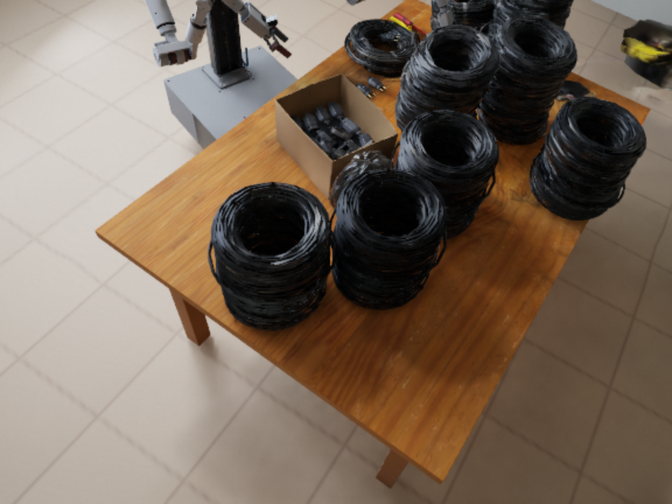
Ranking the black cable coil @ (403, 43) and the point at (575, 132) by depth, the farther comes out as the black cable coil @ (403, 43).
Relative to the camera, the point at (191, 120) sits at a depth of 8.5 ft.
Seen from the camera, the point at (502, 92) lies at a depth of 6.0 ft.
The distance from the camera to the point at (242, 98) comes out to 8.5 ft.
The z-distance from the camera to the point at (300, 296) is 4.3 ft.
